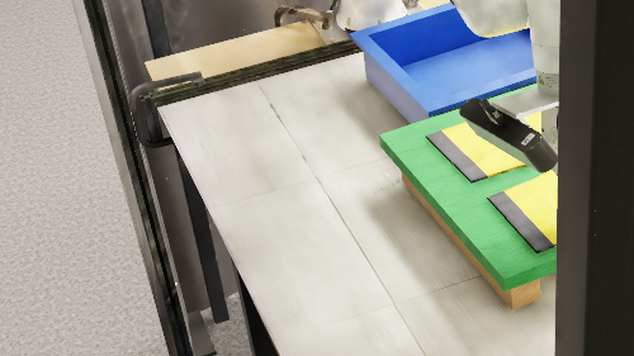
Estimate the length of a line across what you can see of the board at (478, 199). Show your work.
Actual size: about 12.6 cm
Endpoints: (443, 230), (516, 168)
Size in the image = sqrt((516 - 443)^2 + (230 - 168)^2) = 96 px
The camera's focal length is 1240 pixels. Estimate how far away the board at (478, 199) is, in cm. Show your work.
Depth = focal length * actual size / size in the image = 1240 * 12.6 / 96 = 162.8 cm
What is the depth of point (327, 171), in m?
1.79
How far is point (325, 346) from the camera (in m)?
1.50
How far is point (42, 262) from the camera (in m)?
3.01
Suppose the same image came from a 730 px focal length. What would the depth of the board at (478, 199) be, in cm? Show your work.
Depth = focal length * actual size / size in the image = 730 * 12.6 / 96 = 95.8 cm
